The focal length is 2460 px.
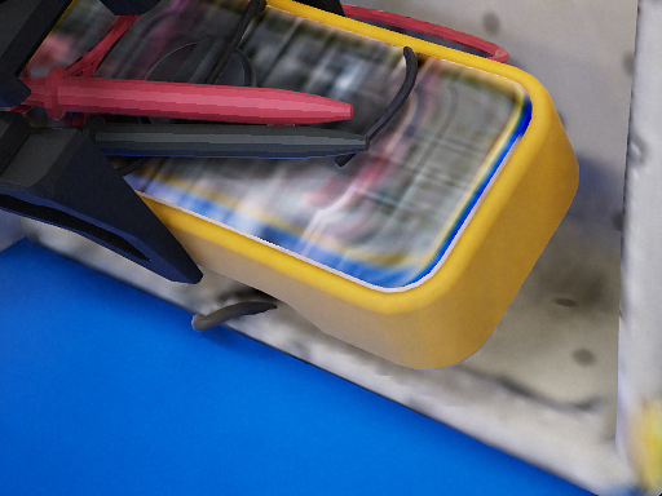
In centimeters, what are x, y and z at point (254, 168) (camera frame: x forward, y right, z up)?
(68.7, -2.1, 2.2)

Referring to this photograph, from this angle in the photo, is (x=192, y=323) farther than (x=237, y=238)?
Yes

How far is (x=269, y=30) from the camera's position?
28.05 inches

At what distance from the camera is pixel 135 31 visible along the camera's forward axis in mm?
729

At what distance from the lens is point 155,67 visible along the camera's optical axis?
28.15 inches

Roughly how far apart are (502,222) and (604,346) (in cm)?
7.1

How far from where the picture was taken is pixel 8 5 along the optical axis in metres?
0.65

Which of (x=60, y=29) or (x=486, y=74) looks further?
(x=60, y=29)

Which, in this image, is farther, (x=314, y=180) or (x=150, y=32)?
(x=150, y=32)

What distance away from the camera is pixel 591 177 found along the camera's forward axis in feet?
2.43

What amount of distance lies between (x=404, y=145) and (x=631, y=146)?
7.3 cm

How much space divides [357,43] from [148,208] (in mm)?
78

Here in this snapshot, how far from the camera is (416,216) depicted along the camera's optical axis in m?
0.66

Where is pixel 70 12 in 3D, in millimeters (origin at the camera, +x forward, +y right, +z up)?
(742, -79, 71)

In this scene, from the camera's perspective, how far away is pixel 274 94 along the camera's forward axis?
2.202ft

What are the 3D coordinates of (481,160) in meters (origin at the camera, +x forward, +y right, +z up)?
(0.663, 0.041, 0.024)

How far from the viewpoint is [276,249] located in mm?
669

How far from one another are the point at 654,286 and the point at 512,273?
4.6 centimetres

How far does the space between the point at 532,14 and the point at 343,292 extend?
0.410ft

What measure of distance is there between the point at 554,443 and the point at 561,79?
116 millimetres

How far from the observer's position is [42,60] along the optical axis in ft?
2.41
